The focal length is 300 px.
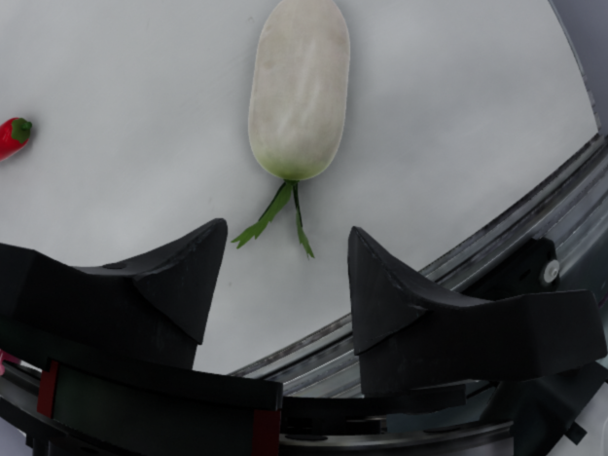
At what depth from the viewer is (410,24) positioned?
18.6 centimetres

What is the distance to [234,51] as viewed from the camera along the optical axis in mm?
189

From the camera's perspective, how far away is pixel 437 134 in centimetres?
21.1

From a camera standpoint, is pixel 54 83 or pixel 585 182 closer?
pixel 54 83

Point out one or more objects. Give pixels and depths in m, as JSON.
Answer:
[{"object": "red chili pepper", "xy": [6, 147], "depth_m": 0.166}, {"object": "white radish", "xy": [308, 95], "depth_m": 0.148}]

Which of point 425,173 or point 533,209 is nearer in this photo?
point 425,173

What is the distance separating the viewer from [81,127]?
19.5 centimetres

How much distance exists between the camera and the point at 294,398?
0.229 feet

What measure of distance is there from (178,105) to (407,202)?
19.0 cm

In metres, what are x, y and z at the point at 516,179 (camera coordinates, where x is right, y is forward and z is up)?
(0.192, 0.224, 0.043)

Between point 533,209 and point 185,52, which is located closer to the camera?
point 185,52

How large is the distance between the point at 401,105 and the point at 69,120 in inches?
10.83

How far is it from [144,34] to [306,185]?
17.9 cm

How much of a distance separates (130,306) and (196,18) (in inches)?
8.43

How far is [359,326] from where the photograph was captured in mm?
119

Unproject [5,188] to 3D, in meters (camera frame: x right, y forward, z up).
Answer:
(-0.313, 0.203, 0.041)

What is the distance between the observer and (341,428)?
6.6 cm

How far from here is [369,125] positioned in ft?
0.683
